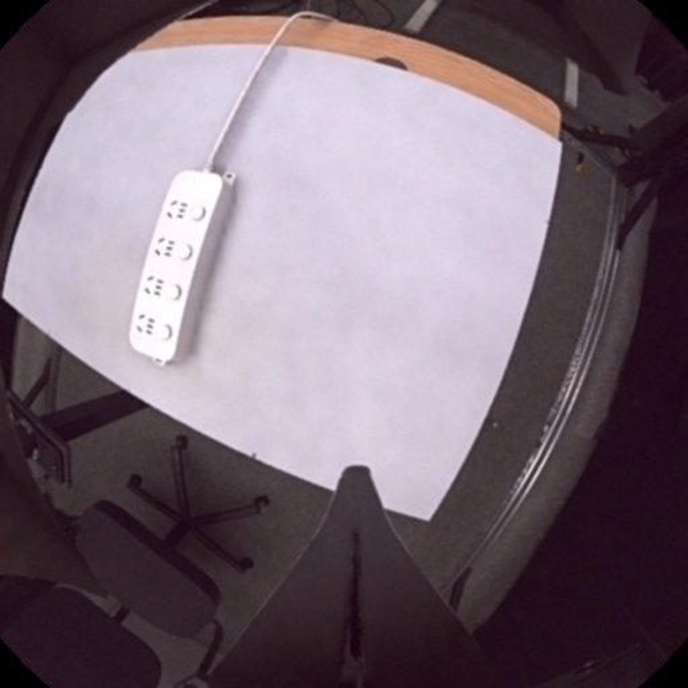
> Please compute the straight-line distance between the surface at (265, 167) and the white power strip near (198, 200). I need it in centimetres. Answer in JSON.
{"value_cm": 8.2}
> Assess if the surface at (368, 327) is at a larger distance from the camera than the surface at (114, 406). Answer in JSON.
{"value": false}
> Is the surface at (559, 449) further away from the camera than the white power strip near (198, 200)? Answer in JSON.
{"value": true}
> The surface at (602, 343) closer than the surface at (58, 262)? Answer in JSON.
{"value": false}
> Need depth of the surface at (265, 167) from the camera. I need it in centimetres. Answer in JSON.
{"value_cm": 29.6}
